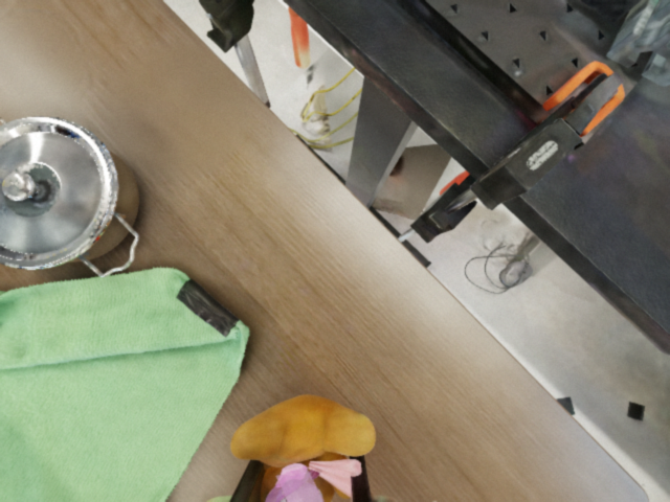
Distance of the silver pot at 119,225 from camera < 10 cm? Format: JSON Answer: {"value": false}
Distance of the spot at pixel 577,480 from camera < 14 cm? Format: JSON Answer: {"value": false}
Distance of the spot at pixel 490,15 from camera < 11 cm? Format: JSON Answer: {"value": false}
